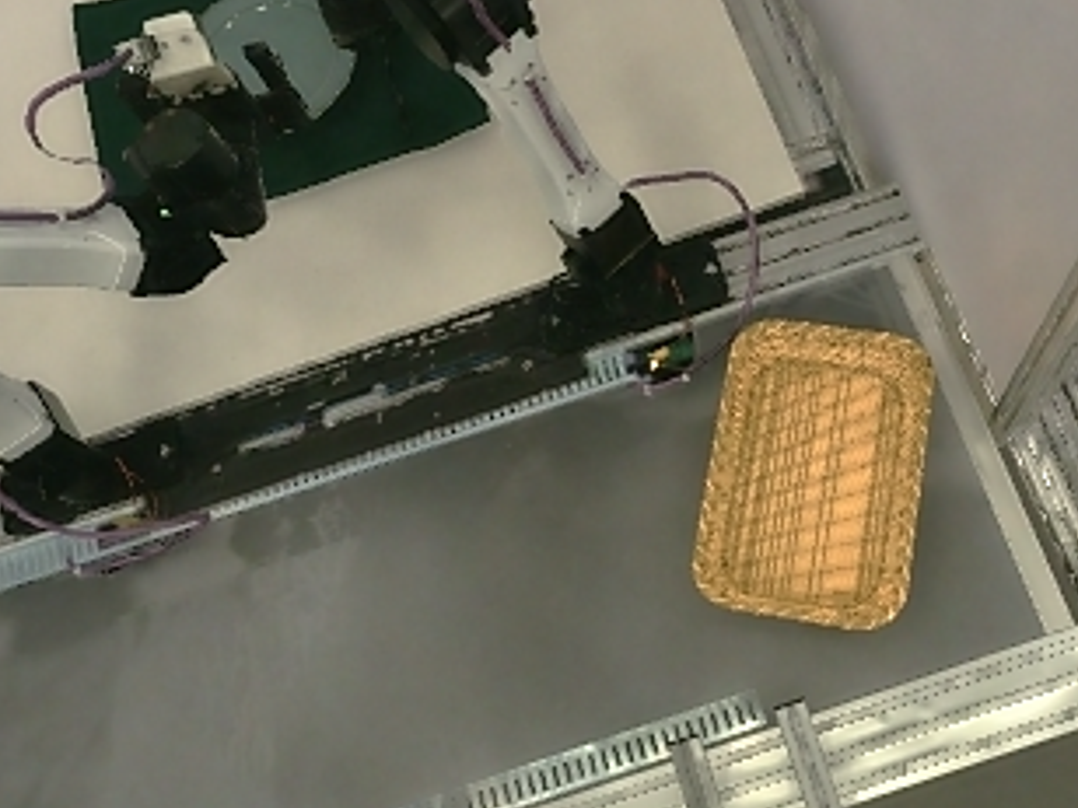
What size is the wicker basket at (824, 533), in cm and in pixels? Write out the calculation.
True size ≈ 29.5 cm
Edge pixels: (793, 618), (841, 329)
Size in pixels = √((841 − 793)² + (618 − 329)²) = 293 px
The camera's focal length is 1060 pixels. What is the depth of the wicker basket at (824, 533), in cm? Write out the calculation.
Depth = focal length × true size ÷ size in pixels = 1060 × 29.5 ÷ 293 = 106.7 cm
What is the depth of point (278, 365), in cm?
117.2
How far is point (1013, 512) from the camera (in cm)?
105.0
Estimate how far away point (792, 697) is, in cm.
101.7
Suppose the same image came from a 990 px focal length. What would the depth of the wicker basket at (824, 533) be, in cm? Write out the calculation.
Depth = focal length × true size ÷ size in pixels = 990 × 29.5 ÷ 293 = 99.7 cm
